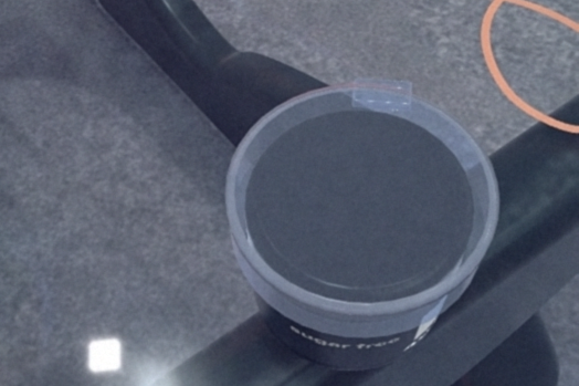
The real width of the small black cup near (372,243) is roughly seven centimetres.
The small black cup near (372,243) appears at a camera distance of seventeen centimetres.
